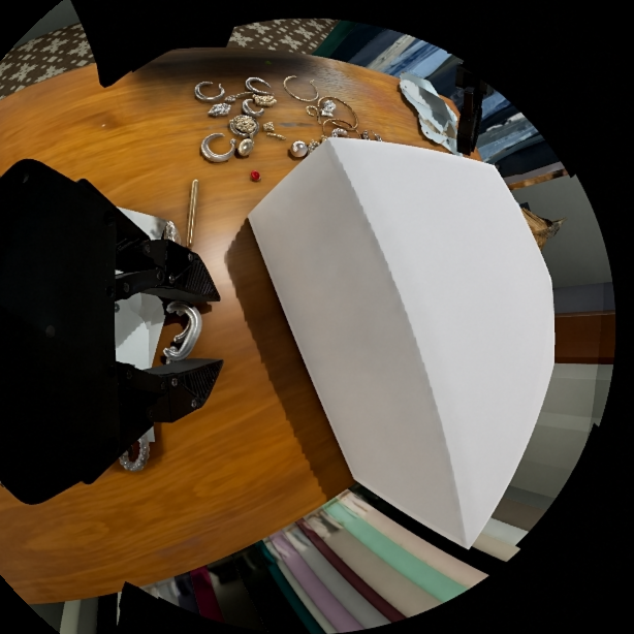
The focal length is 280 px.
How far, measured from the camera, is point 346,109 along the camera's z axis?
0.943ft

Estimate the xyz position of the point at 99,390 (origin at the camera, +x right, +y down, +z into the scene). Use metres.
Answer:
(-0.061, 0.021, 0.060)

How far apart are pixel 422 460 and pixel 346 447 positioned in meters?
0.107

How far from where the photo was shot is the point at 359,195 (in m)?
0.114

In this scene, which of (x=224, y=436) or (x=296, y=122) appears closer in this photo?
(x=224, y=436)

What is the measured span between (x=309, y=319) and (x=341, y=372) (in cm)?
4.4

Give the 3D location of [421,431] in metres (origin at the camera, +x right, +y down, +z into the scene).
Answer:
(0.059, 0.064, 0.140)

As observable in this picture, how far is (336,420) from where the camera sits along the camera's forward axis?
236 millimetres

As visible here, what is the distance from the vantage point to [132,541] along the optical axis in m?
0.151

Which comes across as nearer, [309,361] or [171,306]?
[171,306]

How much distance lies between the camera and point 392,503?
8.19 inches

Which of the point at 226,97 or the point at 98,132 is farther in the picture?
the point at 226,97

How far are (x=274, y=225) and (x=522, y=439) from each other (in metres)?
0.275

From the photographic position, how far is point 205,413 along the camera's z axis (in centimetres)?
19.9

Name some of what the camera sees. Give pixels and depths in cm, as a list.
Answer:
- white box (443, 368): 12.7 cm
- silver hoop (212, 155): 20.1 cm
- white tag (411, 90): 34.7 cm

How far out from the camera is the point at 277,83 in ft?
0.792

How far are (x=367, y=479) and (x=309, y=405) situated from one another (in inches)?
3.73

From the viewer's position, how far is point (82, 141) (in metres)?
0.147
